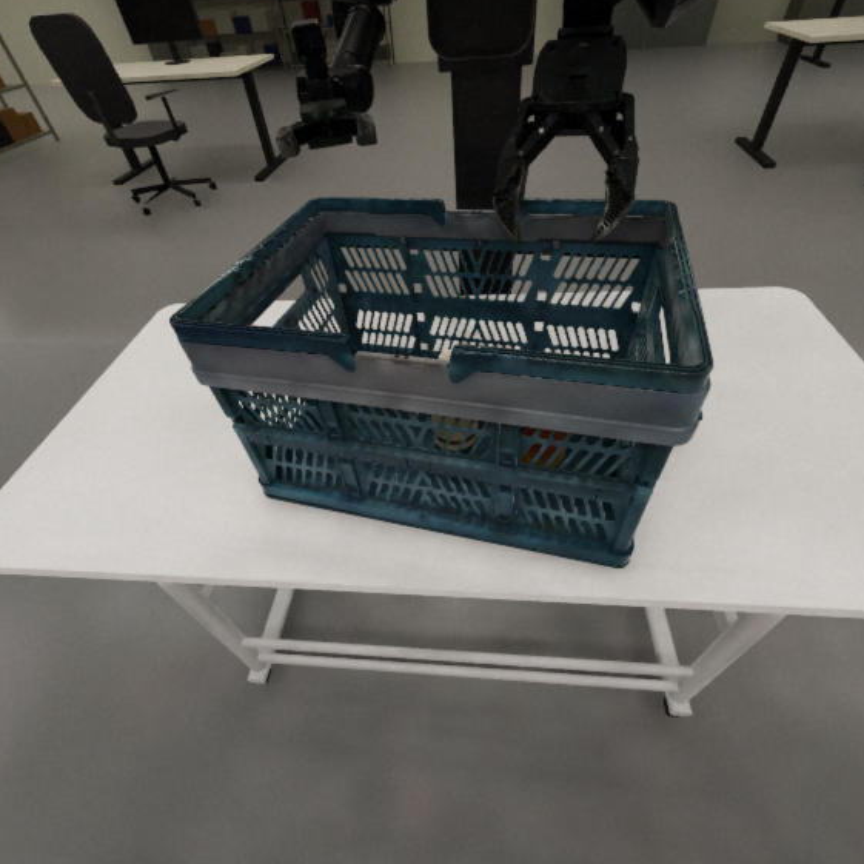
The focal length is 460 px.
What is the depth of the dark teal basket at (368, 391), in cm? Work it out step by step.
True size ≈ 42.3 cm
Edges: (194, 373), (711, 385)
Apparent size = √((711 − 194)² + (385 − 373)²) = 517 px
Depth = focal length × true size / apparent size = 460 × 42.3 / 517 = 37.6 cm
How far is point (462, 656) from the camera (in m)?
0.942
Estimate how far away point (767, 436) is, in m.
0.577
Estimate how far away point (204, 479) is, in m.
0.603
